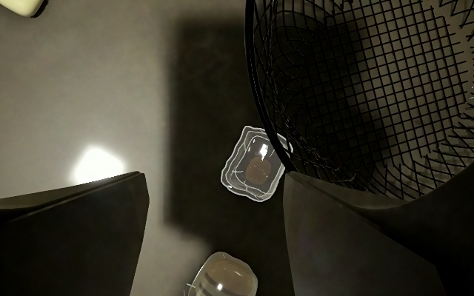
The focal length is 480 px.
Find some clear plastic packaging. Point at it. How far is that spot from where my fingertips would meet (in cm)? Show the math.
Where the fingertips would meet: at (215, 185), depth ≈ 13.0 cm
Clear plastic packaging: at (242, 169), depth ≈ 26.0 cm
Forward = object depth - fingertip depth = 26.0 - 13.0 = 13.0 cm
Right of the fingertips ≈ 0.9 cm
Down from the fingertips ≈ 0.1 cm
Total distance = sqrt(forward^2 + right^2 + down^2) = sqrt(13.0^2 + 0.9^2 + 0.1^2) = 13.0 cm
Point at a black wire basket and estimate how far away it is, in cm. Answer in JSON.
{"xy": [249, 22], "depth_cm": 16.6}
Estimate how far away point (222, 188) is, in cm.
27.7
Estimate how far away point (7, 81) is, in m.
0.259
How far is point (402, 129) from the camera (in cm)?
29.0
